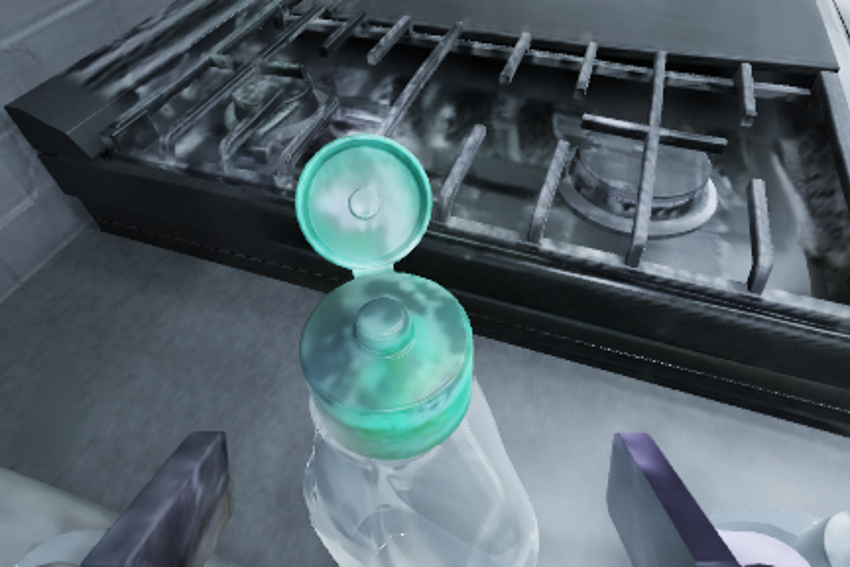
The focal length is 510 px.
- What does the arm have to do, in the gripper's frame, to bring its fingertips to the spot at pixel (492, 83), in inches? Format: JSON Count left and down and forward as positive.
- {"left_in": -2.3, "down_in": -4.4, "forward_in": 16.2}
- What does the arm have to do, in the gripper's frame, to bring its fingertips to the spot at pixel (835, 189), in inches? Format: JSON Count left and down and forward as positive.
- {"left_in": -11.0, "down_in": -1.2, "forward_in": 9.7}
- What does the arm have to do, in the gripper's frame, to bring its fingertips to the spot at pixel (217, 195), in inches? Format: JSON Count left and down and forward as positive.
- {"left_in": 5.8, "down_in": -1.1, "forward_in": 9.4}
